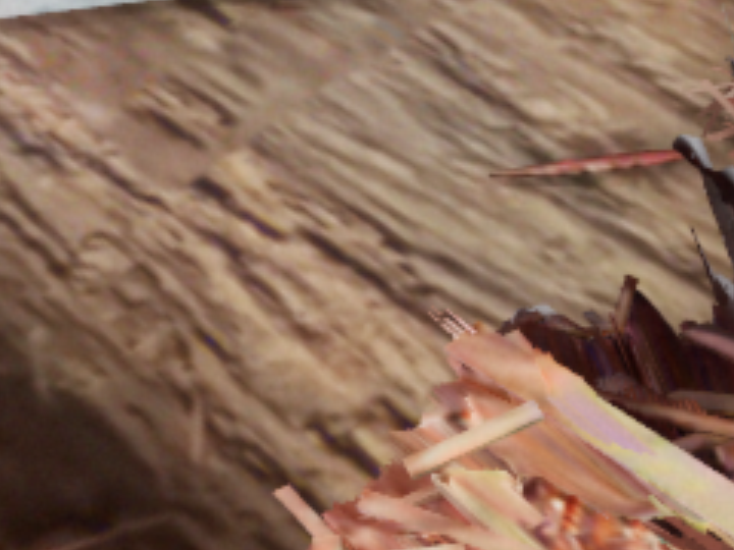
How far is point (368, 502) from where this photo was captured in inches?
8.35

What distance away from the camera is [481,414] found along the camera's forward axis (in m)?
0.22

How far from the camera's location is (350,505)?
216mm

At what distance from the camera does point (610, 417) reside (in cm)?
22.0

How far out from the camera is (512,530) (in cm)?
21.4

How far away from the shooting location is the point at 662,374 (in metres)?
0.31
